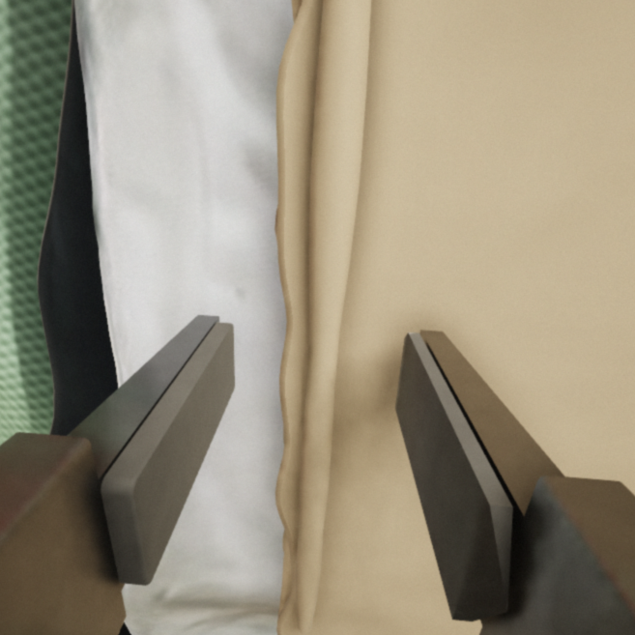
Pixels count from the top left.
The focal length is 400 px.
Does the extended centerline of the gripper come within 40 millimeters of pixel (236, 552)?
nope
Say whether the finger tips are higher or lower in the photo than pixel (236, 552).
higher
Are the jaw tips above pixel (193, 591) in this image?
yep
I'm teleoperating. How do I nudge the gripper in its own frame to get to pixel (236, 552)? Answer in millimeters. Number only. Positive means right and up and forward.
[-25, -80, 20]
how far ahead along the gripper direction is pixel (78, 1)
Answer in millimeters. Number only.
34
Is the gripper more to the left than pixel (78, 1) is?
nope
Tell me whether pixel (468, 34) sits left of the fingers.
nope
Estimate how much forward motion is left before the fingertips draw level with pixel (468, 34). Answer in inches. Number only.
0.3
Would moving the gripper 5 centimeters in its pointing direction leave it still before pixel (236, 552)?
nope
